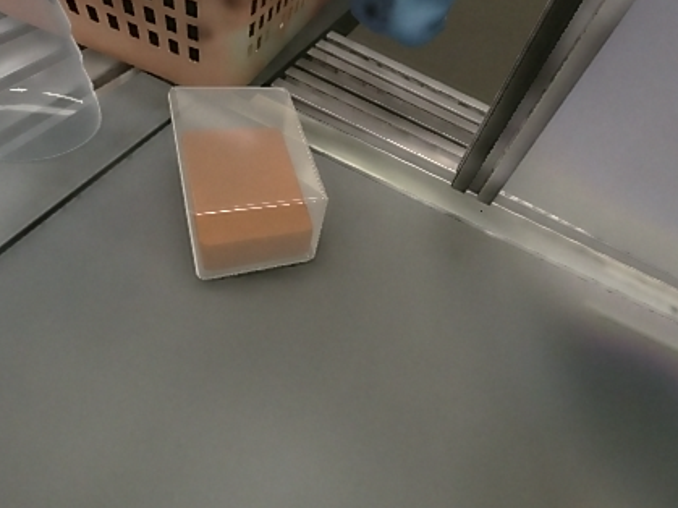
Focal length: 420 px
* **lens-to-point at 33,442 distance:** 16.8 centimetres
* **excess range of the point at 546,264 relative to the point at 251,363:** 5.4 centimetres
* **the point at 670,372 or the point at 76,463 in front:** The point at 76,463
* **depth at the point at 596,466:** 18.5 centimetres
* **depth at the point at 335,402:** 18.6 centimetres
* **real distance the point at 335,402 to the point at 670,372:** 19.2 centimetres
